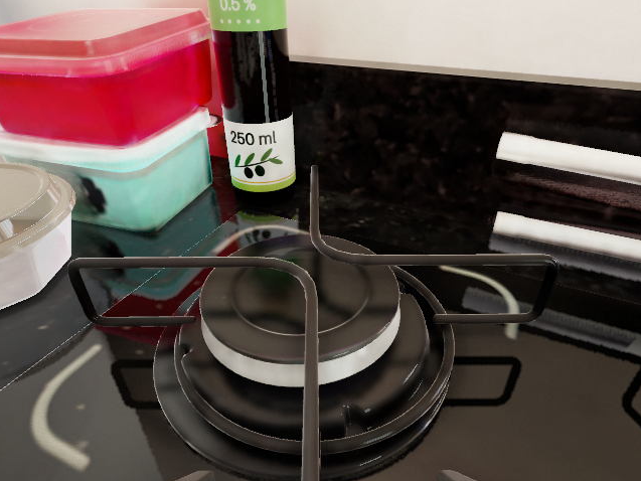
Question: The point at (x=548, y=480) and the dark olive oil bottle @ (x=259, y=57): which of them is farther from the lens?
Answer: Probably the dark olive oil bottle @ (x=259, y=57).

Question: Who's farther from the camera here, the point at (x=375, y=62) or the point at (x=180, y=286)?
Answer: The point at (x=375, y=62) is deeper.

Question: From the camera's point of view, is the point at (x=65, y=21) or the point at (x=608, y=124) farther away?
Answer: Farther: the point at (x=65, y=21)

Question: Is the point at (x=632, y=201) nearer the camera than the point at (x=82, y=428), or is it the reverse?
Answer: Pretty sure it's the point at (x=82, y=428).

